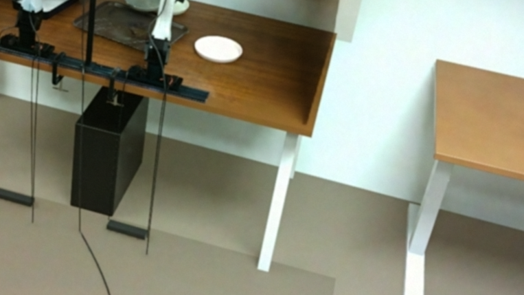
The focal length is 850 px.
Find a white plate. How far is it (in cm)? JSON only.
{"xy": [211, 44], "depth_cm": 336.5}
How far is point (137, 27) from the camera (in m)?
3.42
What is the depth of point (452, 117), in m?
3.10
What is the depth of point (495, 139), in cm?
300.4
